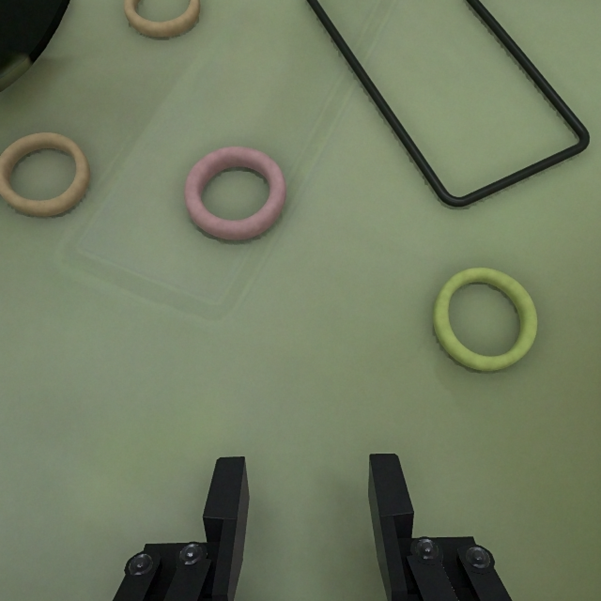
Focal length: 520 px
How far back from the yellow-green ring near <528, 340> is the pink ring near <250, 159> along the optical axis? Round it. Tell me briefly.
0.03 meters behind.
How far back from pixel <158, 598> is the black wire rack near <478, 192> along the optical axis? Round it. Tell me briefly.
0.11 meters behind.
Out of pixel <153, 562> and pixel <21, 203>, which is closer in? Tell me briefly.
Pixel <153, 562> is the nearer one.
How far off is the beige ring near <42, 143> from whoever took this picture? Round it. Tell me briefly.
It's roughly 0.22 meters from the lens.
